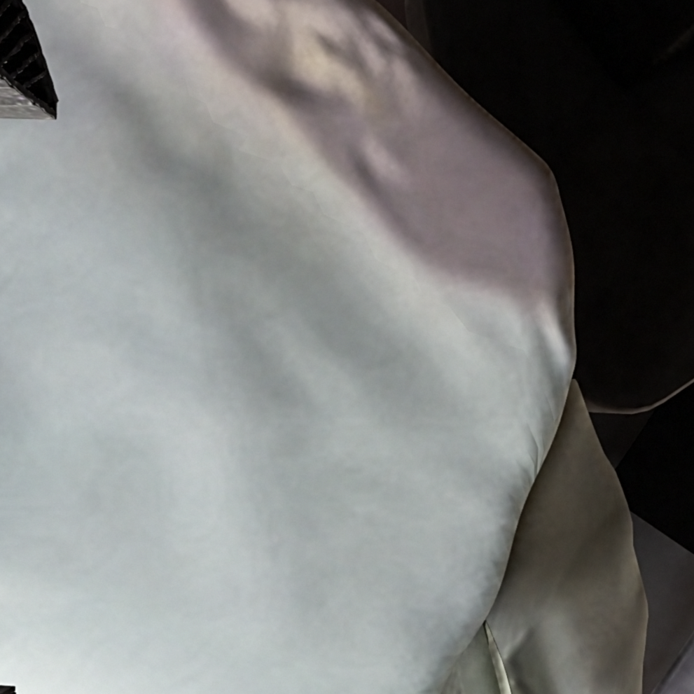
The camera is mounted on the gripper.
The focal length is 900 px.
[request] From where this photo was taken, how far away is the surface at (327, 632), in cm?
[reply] 27.4 cm
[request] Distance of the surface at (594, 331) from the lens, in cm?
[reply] 92.4 cm
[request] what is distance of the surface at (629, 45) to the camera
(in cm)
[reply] 87.1 cm
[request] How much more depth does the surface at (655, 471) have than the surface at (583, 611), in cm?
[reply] 80.9 cm
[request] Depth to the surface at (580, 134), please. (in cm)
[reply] 93.5 cm
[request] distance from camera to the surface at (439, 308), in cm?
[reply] 28.1 cm
